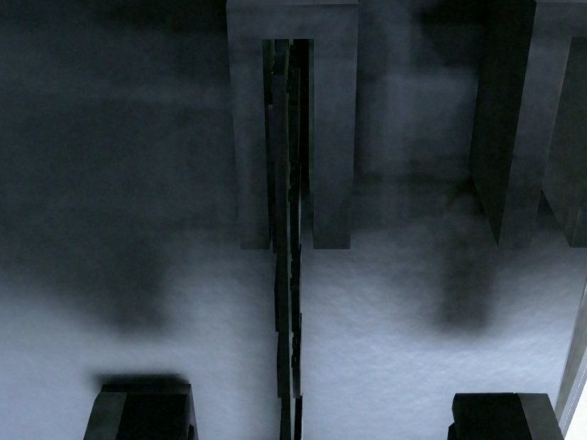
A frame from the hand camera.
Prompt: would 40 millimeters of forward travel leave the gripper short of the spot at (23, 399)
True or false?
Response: False

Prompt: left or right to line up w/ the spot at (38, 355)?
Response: Left

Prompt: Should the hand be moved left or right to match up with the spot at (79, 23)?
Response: Left

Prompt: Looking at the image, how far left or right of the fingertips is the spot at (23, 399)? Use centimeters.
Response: Left by 5.9 centimeters

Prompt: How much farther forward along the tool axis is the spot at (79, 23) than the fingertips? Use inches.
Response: 0.7 inches

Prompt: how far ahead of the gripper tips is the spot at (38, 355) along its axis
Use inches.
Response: 0.7 inches

